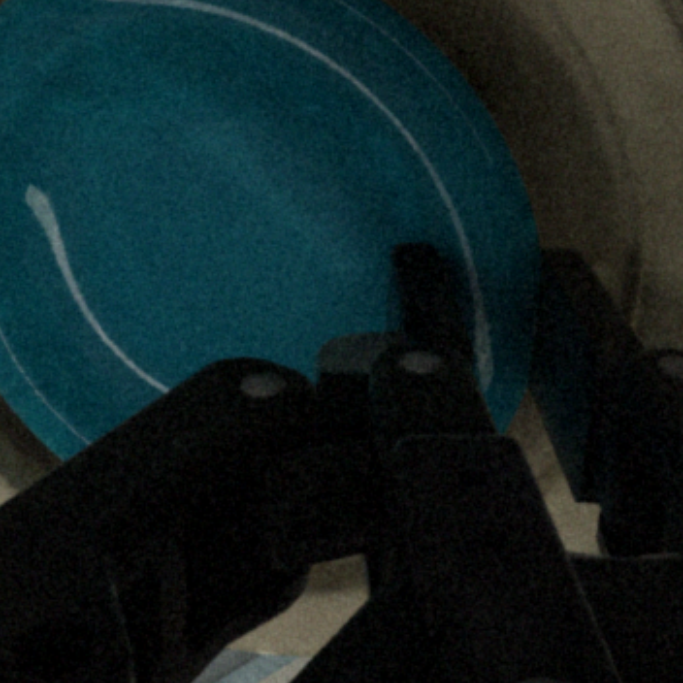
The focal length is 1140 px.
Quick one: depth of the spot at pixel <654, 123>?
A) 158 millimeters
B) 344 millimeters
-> A
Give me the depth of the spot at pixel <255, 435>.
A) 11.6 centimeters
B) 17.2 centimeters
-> A
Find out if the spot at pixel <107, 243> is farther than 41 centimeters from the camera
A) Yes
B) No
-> B
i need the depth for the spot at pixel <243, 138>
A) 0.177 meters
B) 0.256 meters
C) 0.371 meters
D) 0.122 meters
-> A
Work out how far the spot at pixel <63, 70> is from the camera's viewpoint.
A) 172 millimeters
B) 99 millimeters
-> A
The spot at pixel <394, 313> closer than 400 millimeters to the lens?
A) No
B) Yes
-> B
